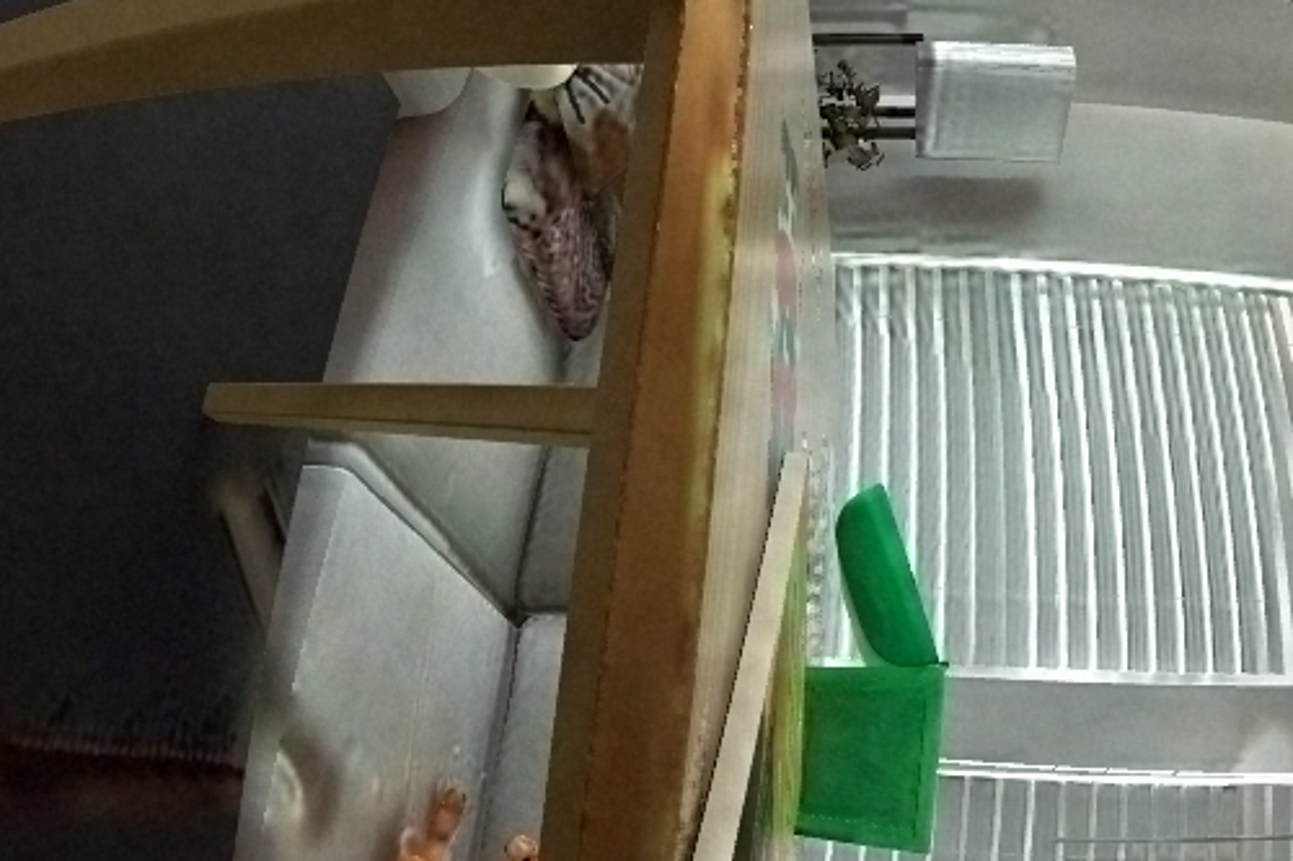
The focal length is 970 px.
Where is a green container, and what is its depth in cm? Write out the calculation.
Pixel: (883, 701)
Edges: (859, 845), (892, 507)
Size in pixels = √((892 − 859)² + (845 − 507)²) = 340 px
Physical size ≈ 14.0 cm
Distance from the camera = focal length × physical size / size in pixels = 970 × 14.0 / 340 = 39.9 cm
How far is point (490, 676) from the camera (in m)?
1.416
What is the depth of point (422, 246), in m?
1.163
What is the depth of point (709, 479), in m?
0.142
